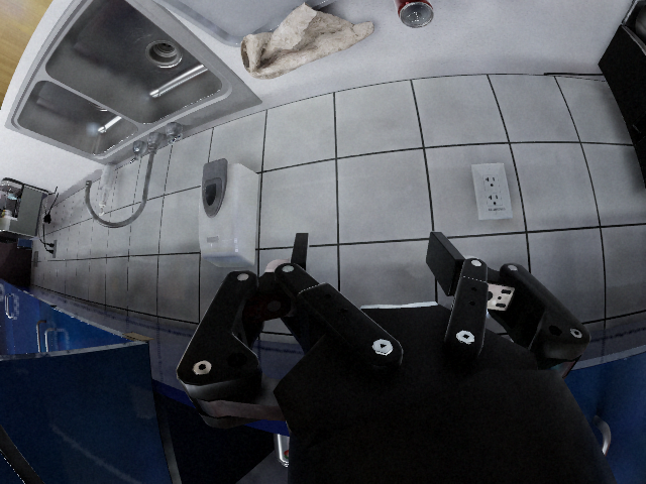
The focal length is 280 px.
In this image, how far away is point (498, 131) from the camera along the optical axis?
0.51 meters

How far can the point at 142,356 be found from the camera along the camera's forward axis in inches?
10.75

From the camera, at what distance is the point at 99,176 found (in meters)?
1.07

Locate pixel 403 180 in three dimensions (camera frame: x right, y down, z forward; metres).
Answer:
(0.171, -0.130, 0.576)

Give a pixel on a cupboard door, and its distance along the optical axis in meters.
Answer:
(20, 335), 0.615 meters

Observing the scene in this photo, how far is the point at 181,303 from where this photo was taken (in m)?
0.75

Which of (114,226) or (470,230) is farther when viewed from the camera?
(114,226)

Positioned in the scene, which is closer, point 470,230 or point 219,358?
point 219,358

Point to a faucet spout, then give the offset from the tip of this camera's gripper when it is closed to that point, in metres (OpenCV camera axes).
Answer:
(150, 163), offset (-0.591, -0.255, 0.612)

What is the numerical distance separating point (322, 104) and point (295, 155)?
6.24 inches

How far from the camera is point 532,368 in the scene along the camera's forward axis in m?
0.06

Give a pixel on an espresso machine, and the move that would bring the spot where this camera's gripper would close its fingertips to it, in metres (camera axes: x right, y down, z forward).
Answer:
[29, 196], offset (-1.696, -0.261, 0.798)

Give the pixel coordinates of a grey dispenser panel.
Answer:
[218,184]

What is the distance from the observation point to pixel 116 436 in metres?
0.20

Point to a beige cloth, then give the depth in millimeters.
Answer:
(293, 42), 426 millimeters

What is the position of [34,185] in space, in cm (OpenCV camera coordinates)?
(-165.7, -32.8, 99.2)

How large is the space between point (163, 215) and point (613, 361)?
3.462 feet

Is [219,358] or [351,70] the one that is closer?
[219,358]

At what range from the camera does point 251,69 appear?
1.568ft

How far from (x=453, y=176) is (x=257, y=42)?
1.562 ft

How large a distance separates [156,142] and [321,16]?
0.68 meters

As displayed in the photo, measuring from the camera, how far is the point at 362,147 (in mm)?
618
